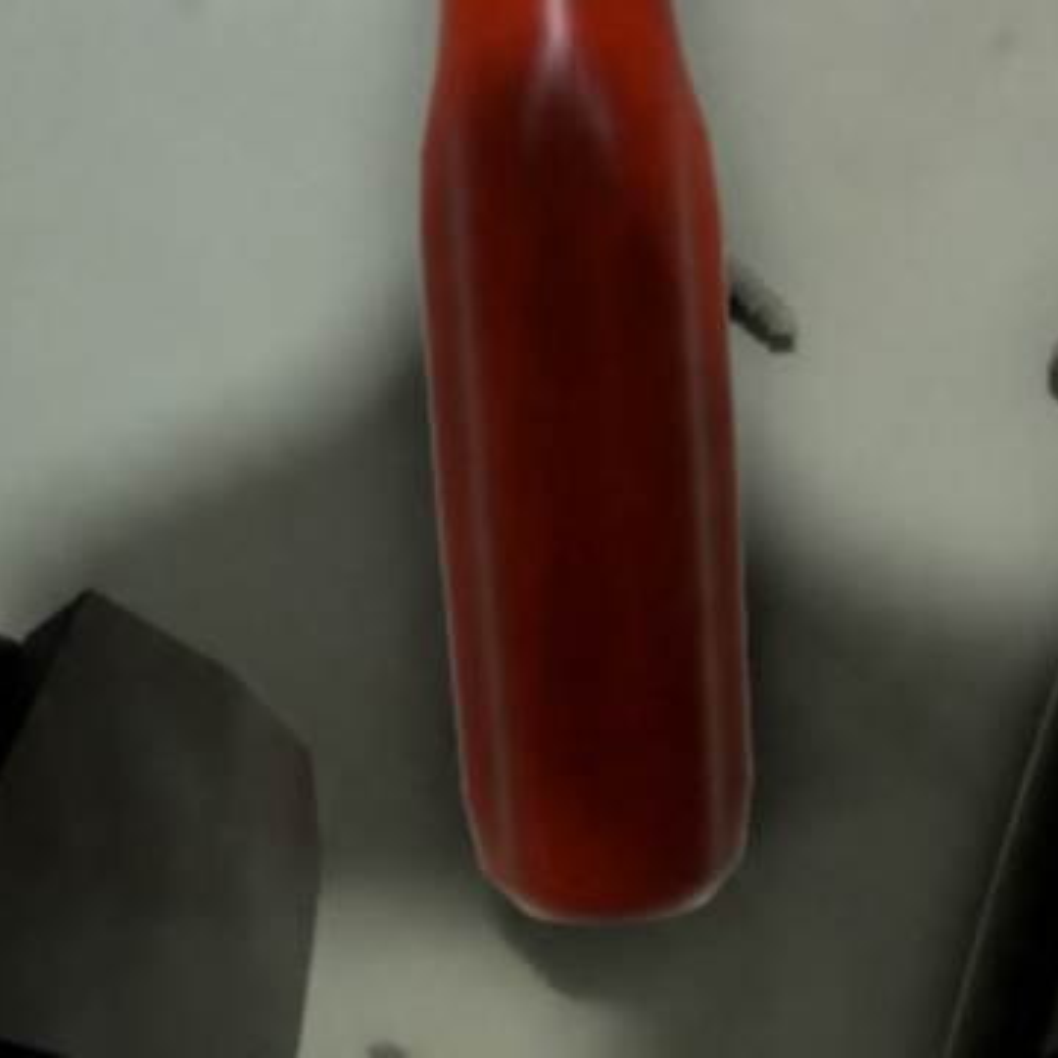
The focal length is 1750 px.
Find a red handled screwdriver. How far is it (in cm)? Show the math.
Pixel: (536, 133)
Edges: (435, 468), (737, 448)
Span in the image = sqrt((737 - 435)**2 + (468 - 448)**2) = 303 px
Real span ~ 2.8 cm
Distance from the camera = focal length * real span / span in the image = 1750 * 2.8 / 303 = 16.2 cm
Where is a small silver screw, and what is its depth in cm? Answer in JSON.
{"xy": [739, 280], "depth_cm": 17.1}
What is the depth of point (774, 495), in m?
0.176
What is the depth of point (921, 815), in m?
0.178
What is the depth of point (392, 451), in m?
0.176
